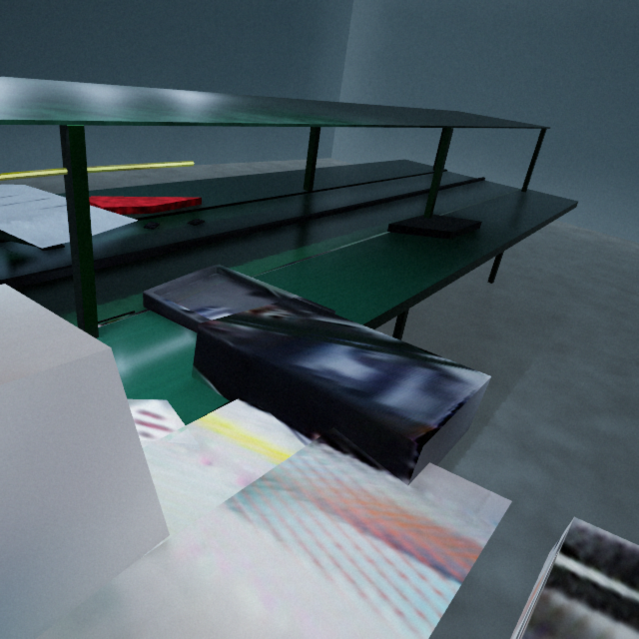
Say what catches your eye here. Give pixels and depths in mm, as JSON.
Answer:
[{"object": "red tray", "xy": [143, 208], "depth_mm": 1888}]

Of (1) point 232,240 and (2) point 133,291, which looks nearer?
(2) point 133,291

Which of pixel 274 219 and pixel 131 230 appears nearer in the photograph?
pixel 131 230

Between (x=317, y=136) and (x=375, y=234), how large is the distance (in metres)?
0.750

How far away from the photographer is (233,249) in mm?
1723

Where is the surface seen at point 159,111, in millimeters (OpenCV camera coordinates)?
(-382, -497, 1153)

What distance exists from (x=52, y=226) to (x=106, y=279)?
33.6cm

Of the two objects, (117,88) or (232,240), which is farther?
(232,240)

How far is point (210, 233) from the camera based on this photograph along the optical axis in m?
1.842

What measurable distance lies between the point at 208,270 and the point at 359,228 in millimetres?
975

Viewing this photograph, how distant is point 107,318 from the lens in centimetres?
118.1

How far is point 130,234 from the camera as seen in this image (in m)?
1.714

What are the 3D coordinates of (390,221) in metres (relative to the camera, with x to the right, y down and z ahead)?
(0.350, -0.482, 2.368)

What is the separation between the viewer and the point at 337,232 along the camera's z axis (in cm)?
208.3

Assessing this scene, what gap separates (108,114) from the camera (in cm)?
99.1

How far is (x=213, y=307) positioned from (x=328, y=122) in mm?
706

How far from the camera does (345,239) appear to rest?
2010mm

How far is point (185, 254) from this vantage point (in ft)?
5.310
